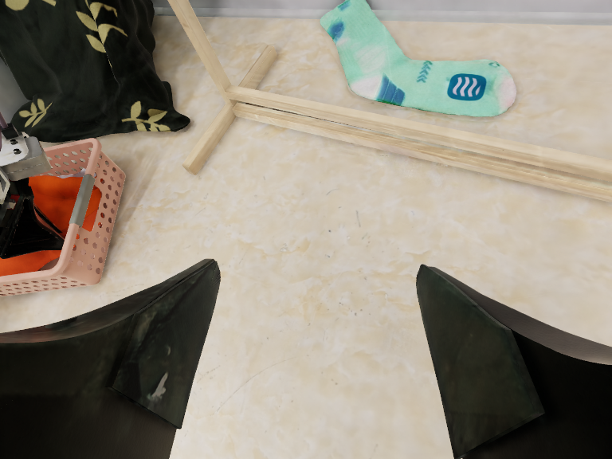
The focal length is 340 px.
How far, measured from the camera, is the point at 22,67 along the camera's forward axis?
66.4cm

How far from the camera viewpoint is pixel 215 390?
15.17 inches

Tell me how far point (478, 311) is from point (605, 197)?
0.398 meters

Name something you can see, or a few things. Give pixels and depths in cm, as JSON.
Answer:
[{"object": "green sock", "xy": [369, 48], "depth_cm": 55.9}, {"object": "wooden drying rack stand", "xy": [495, 163], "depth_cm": 40.8}, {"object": "pink basket", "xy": [75, 260], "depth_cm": 44.3}]

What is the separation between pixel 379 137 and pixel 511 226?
0.195 m

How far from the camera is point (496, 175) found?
421mm

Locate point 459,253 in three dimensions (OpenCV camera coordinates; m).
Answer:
(0.175, 0.028, 0.392)

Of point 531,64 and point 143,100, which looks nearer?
point 531,64

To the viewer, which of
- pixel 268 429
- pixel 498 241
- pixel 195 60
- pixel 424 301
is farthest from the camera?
pixel 195 60

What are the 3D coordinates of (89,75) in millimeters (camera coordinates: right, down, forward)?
(-368, -263, 587)

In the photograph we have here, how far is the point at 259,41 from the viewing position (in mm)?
648

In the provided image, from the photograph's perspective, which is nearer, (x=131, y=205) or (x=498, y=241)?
(x=498, y=241)

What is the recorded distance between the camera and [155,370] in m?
0.098

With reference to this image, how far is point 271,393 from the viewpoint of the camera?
0.371m

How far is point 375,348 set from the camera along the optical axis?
0.367 m

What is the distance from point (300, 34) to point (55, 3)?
0.385m

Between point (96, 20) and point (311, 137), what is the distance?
36.1 cm

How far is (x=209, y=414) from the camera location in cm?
37.5
